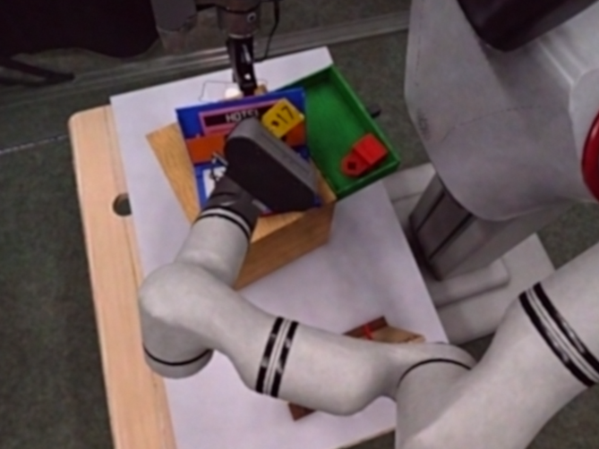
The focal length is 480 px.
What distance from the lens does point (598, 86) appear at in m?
0.333

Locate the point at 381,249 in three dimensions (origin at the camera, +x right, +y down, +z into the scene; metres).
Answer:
(0.160, 0.047, 0.930)

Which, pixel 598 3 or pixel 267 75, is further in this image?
pixel 267 75

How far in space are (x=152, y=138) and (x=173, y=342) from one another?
0.487 meters

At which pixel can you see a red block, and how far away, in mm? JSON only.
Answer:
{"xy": [369, 148], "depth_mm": 781}

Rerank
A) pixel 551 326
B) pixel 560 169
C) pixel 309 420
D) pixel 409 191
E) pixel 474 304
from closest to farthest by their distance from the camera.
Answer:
pixel 551 326
pixel 560 169
pixel 309 420
pixel 474 304
pixel 409 191

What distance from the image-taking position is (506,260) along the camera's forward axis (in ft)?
4.124

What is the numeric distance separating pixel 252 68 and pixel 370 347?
1.497ft

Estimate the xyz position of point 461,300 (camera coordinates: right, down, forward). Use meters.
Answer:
(0.411, 0.193, 1.213)

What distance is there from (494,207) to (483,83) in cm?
17.8

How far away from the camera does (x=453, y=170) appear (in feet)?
1.795

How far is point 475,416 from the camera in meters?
0.298

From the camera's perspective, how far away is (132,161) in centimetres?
99.1

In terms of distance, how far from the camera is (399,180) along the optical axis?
1.335 metres

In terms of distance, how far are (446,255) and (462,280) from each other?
15.7 centimetres

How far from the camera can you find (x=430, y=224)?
3.646ft

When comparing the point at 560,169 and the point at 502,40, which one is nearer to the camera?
the point at 502,40

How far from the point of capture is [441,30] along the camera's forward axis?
1.469 ft
